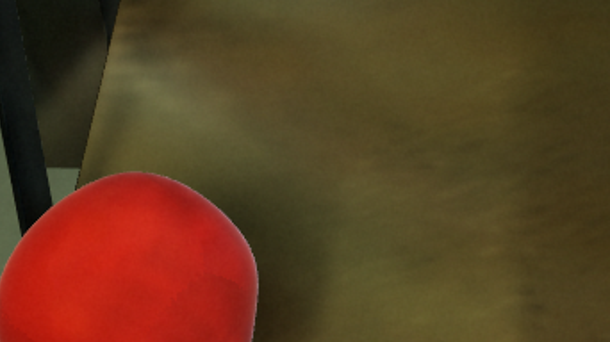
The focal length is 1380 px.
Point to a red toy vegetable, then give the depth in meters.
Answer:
(152, 310), 0.258 meters

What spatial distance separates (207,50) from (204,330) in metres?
0.098

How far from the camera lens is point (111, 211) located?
10.50 inches

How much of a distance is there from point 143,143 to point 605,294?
116 millimetres

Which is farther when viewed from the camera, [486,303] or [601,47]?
[601,47]

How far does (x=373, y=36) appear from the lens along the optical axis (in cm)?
33.2

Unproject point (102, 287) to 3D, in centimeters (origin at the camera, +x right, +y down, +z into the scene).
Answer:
(-3.8, 2.2, 25.8)

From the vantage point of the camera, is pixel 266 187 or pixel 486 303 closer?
pixel 486 303

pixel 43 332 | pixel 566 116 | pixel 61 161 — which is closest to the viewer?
pixel 43 332

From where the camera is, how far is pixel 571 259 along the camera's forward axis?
0.294 m

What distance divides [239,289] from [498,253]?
0.199 feet

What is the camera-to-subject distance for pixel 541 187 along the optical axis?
0.994 feet

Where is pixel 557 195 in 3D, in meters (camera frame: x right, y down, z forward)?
(0.055, 0.005, 0.301)

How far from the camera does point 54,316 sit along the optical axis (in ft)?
0.853

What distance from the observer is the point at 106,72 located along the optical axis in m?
0.345

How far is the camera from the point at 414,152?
1.031 ft

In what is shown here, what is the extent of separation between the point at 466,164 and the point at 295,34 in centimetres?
5.7

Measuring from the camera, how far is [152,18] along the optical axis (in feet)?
1.148
